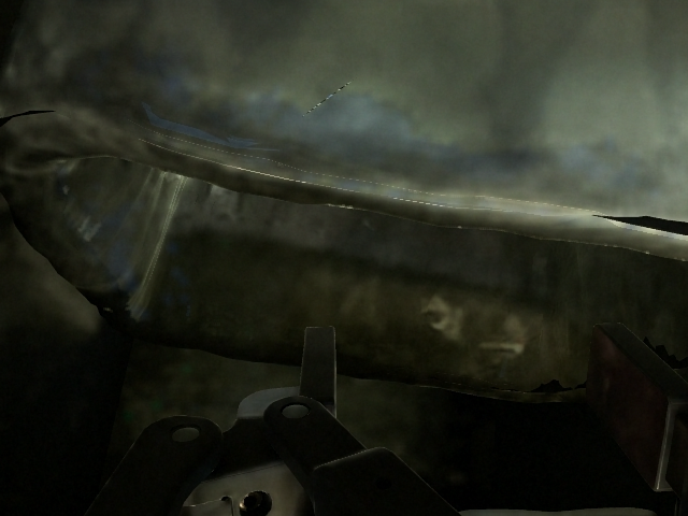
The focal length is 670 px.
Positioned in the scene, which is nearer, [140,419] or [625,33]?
[625,33]

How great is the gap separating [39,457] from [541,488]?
0.459 metres

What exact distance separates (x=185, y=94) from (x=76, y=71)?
0.101 ft

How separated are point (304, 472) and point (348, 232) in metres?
0.484

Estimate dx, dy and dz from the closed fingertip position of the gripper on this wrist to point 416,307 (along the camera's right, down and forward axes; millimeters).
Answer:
(34, 19, 407)

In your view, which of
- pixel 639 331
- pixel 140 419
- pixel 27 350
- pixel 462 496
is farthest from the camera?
pixel 462 496

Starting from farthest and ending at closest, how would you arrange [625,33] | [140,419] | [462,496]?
[462,496] → [140,419] → [625,33]

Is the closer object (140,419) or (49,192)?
(49,192)

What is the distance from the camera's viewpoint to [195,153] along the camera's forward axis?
0.191 meters

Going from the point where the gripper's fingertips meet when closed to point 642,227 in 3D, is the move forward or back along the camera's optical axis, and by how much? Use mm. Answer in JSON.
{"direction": "forward", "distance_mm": 46}

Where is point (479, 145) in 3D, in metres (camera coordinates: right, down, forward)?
(0.042, -0.035, 0.206)

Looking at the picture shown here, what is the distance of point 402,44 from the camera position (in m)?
0.211

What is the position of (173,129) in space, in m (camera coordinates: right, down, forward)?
(-0.048, -0.036, 0.189)

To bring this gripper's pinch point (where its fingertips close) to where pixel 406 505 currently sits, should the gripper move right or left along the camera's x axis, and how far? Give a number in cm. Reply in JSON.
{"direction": "left", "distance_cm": 2.1}

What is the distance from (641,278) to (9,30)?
0.404 m

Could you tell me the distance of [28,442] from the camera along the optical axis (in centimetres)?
36.9

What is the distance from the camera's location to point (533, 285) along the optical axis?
59.6cm

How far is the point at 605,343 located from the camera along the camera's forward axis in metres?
0.156

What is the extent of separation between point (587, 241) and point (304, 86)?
4.22 inches

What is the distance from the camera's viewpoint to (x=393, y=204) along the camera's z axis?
0.663 ft

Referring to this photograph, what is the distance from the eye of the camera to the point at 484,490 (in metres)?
0.751

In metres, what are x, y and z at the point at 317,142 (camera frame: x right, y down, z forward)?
(-0.008, -0.034, 0.195)

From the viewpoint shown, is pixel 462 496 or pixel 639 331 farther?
pixel 462 496

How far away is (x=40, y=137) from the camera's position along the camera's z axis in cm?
20.0

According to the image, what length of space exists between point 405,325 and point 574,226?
36.5 cm

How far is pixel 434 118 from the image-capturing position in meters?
0.205

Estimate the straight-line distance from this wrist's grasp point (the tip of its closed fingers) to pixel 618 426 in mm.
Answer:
41
